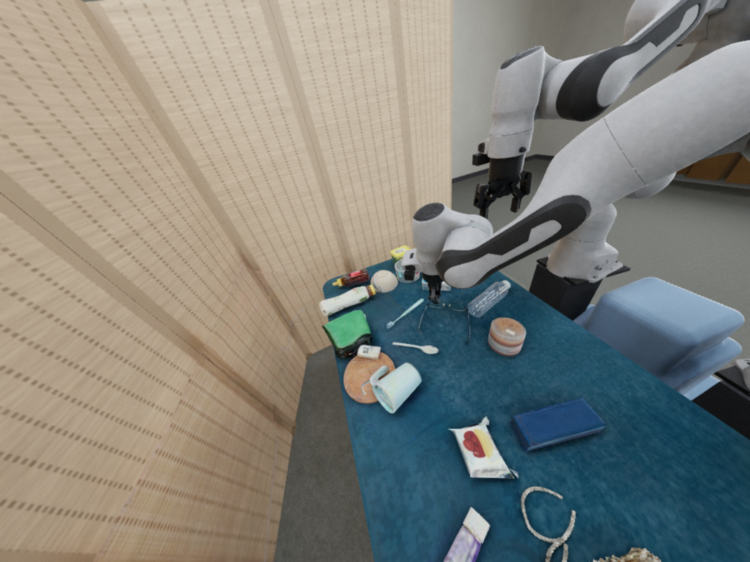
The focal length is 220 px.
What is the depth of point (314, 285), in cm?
138.4
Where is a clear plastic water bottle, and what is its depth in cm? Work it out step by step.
Pixel: (482, 299)
Edge pixels: (470, 313), (505, 284)
Span in the image = sqrt((505 - 470)^2 + (313 - 284)^2) = 45 px
Real span: about 15.8 cm
Distance = focal length * real span / span in the image = 220 * 15.8 / 45 = 77.2 cm
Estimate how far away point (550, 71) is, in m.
0.445
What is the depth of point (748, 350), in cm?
114.6
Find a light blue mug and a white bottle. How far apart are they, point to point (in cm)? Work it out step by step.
Light blue mug: at (390, 399), depth: about 50.0 cm
White bottle: at (334, 307), depth: about 83.6 cm
Gap in the image plane: about 25.3 cm
Depth gap = 83.6 - 50.0 = 33.6 cm
Straight-line distance = sqrt(gap in the image plane^2 + depth gap^2) = sqrt(25.3^2 + 33.6^2) = 42.1 cm
